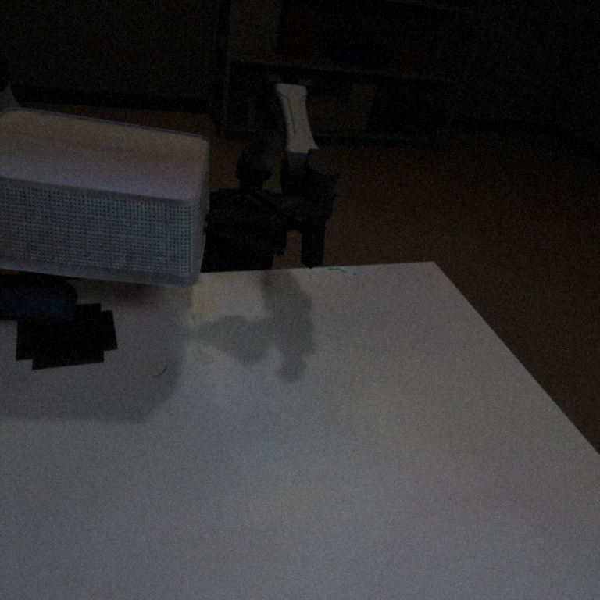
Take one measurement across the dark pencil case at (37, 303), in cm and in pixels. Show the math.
Real size ~ 7.3 cm
Opposite edges: (36, 321), (39, 276)
Size in pixels = sqrt((39 - 36)**2 + (321 - 276)**2) = 45 px
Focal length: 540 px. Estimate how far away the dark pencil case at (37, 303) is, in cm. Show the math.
Depth = focal length * real size / size in pixels = 540 * 7.3 / 45 = 87.6 cm
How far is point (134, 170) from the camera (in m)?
0.757
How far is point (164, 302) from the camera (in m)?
0.966
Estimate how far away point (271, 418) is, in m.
0.801
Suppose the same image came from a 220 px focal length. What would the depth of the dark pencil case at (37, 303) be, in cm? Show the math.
Depth = focal length * real size / size in pixels = 220 * 7.3 / 45 = 35.7 cm
